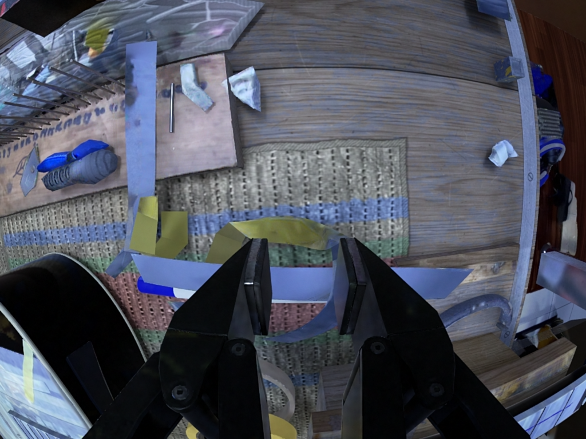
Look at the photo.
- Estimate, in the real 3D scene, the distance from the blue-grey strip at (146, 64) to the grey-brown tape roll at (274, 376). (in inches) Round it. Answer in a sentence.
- In the real scene, the blue-grey strip at (146, 64) and the grey-brown tape roll at (274, 376) are separated by 9 inches, point to point.
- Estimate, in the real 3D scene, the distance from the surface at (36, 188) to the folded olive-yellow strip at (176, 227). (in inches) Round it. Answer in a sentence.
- In the real scene, the surface at (36, 188) and the folded olive-yellow strip at (176, 227) are separated by 5 inches, point to point.
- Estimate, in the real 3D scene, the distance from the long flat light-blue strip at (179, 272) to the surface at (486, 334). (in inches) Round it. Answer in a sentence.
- In the real scene, the long flat light-blue strip at (179, 272) and the surface at (486, 334) are separated by 10 inches, point to point.
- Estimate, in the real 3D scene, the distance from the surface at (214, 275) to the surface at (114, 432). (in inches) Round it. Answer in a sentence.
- In the real scene, the surface at (214, 275) and the surface at (114, 432) are separated by 2 inches, point to point.
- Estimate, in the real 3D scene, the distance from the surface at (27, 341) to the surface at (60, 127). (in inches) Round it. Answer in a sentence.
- In the real scene, the surface at (27, 341) and the surface at (60, 127) are separated by 6 inches, point to point.
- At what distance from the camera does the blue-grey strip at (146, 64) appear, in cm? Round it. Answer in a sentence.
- From where the picture was taken, the blue-grey strip at (146, 64) is about 14 centimetres away.
